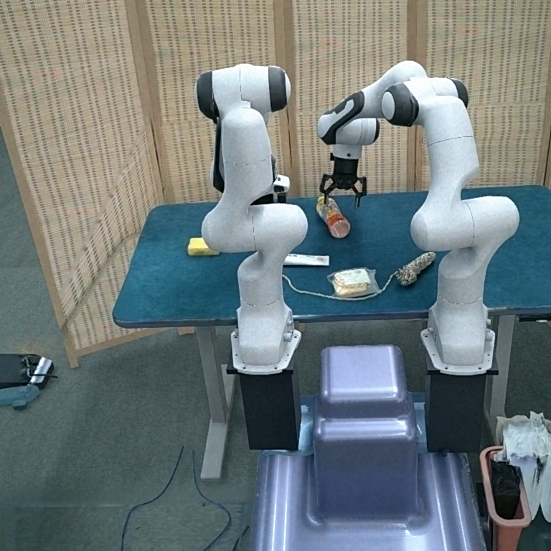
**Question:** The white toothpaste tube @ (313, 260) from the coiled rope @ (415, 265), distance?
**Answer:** 0.3 m

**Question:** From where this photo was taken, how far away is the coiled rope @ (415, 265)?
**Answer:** 2.2 m

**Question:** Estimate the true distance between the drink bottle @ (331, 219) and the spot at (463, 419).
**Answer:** 0.8 m

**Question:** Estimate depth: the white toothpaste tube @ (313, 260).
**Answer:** 2.3 m

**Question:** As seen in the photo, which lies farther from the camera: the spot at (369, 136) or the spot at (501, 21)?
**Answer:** The spot at (501, 21)

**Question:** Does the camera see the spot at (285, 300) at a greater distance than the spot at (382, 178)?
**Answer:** No

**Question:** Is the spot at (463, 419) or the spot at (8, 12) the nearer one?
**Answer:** The spot at (463, 419)

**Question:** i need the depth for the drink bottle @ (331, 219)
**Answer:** 2.5 m

